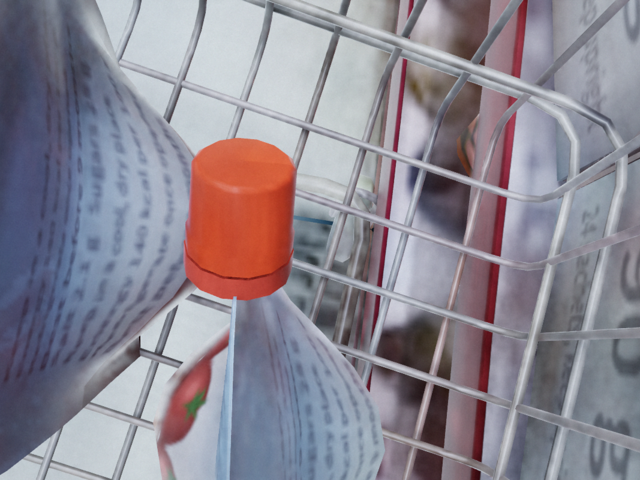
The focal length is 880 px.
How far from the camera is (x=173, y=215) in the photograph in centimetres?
22.1

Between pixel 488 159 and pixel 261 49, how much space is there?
91mm

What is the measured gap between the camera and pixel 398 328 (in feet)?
2.197

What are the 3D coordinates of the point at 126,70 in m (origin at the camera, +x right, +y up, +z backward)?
(-0.180, 0.158, -0.824)

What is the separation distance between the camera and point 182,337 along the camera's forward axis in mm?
800

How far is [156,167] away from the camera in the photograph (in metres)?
0.219

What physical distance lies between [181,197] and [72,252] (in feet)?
0.131

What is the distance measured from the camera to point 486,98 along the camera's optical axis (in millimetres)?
388

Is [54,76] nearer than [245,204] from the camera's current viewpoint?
No

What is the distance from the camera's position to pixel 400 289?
0.673 m

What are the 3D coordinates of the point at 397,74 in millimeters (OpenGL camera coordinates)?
(61, 130, -690)

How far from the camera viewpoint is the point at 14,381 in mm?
174

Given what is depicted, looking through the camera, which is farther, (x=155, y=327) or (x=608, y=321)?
(x=155, y=327)

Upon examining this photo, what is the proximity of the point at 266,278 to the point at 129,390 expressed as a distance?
68.3 cm

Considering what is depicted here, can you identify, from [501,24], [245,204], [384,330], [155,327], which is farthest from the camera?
[155,327]

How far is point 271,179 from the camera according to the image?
0.132 metres

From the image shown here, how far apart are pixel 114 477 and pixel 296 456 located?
0.144m

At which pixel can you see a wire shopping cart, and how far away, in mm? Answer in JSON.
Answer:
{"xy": [351, 231], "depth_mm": 749}
